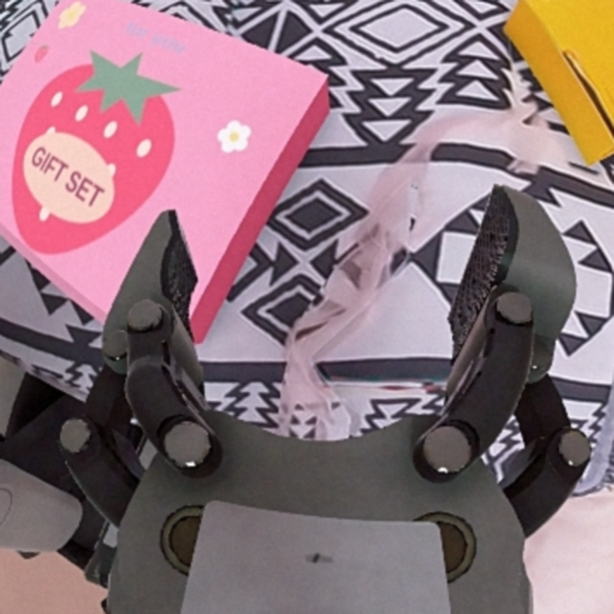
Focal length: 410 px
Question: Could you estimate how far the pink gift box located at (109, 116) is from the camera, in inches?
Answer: 11.2 in

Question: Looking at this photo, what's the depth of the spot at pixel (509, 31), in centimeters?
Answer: 30.5 cm

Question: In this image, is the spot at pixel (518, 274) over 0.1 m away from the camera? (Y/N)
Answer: N

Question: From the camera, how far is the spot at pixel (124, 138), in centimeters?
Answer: 28.2 cm

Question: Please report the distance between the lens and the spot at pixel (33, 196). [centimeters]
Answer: 29.1 cm

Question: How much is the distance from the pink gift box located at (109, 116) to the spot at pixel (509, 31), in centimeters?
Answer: 38.7 cm

